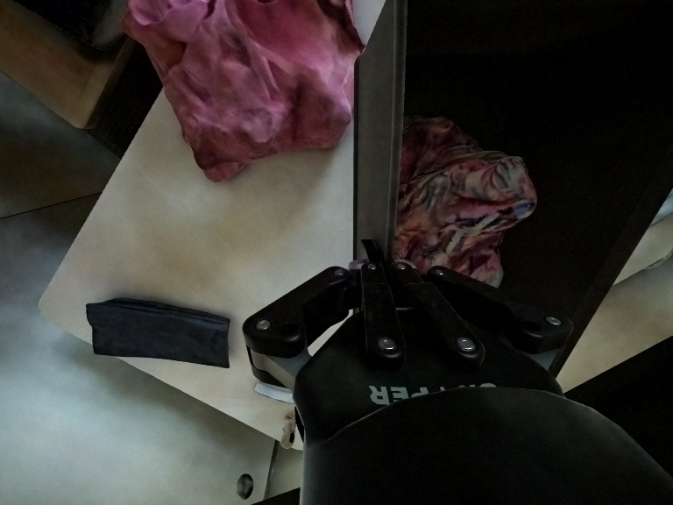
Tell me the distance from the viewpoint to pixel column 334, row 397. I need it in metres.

~0.068 metres.

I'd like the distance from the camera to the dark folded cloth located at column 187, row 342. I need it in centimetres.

~47.4 centimetres.

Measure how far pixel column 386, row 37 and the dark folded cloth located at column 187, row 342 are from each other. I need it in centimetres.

~54.9 centimetres.

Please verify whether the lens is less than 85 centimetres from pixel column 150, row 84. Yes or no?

No.

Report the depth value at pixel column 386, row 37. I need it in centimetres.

~11.3 centimetres.

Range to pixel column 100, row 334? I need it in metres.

~0.466 metres.

